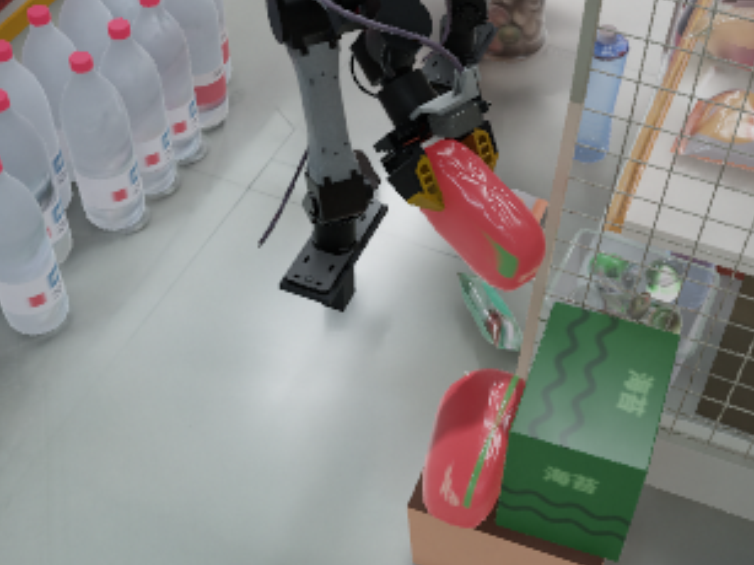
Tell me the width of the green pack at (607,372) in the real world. 0.15 metres.
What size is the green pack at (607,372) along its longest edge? 0.28 metres.
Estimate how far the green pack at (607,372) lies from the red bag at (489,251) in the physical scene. 0.22 metres.
